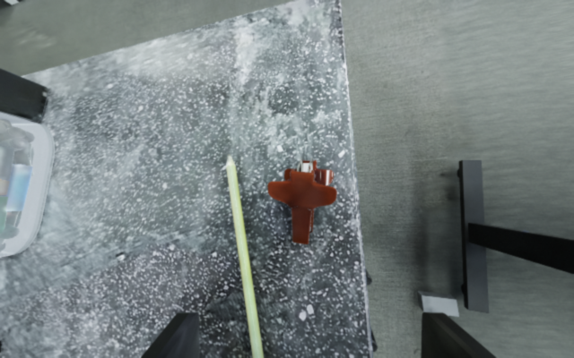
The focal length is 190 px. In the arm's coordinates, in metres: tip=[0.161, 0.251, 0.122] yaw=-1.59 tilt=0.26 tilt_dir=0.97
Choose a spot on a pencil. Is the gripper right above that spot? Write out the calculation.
Pencil: at (232, 176)
Spot straight below the gripper: (315, 266)
Gap right in the image ≈ -0.064 m
Gap up in the image ≈ 0.067 m
Image right, in the arm's axes = (cos(yaw), sin(yaw)) = (cos(-1.59), sin(-1.59)) = (-0.019, -1.000)
Image up, in the arm's axes = (-sin(yaw), cos(yaw)) = (1.000, -0.019)
Move = gap right · image right + gap up · image up = -0.064 · (-0.019, -1.000) + 0.067 · (1.000, -0.019) = (0.068, 0.063) m
Target = tip + move = (0.161, 0.251) + (0.068, 0.063) = (0.229, 0.314) m
Distance to move = √(0.068² + 0.063²) = 0.093 m
Lined up (within 0.02 m)? 0.093 ≥ 0.02, so no
